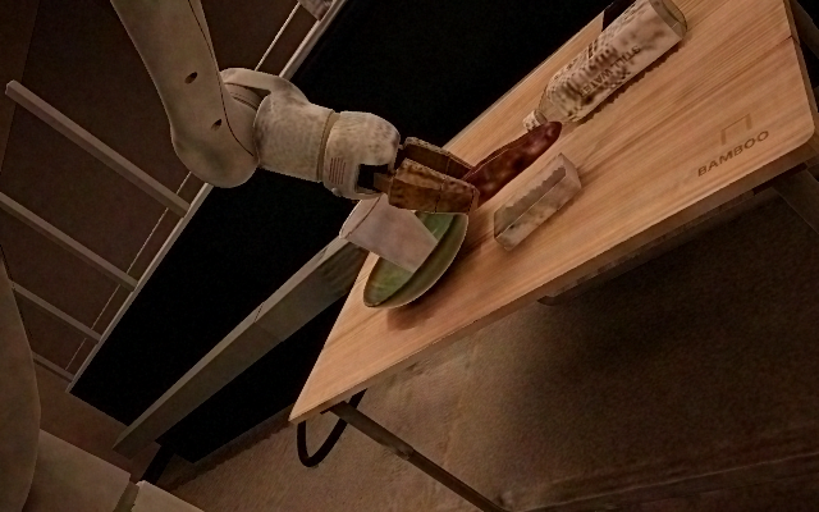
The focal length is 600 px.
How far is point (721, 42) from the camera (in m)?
0.583
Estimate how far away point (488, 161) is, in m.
0.635
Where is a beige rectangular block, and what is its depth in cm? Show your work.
Pixel: (512, 219)
Opposite edges: (495, 240), (575, 166)
Span in pixels = sqrt((575 - 495)^2 + (240 - 166)^2) = 109 px
Real span ≈ 11.8 cm
Distance from the camera = focal length * real span / span in pixels = 600 * 11.8 / 109 = 65.0 cm
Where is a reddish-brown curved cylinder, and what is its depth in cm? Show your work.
Pixel: (483, 176)
Opposite edges: (476, 187), (555, 121)
Span in pixels = sqrt((555 - 476)^2 + (187 - 121)^2) = 103 px
Real span ≈ 10.5 cm
Distance from the camera = focal length * real span / span in pixels = 600 * 10.5 / 103 = 61.2 cm
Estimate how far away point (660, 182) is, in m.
0.516
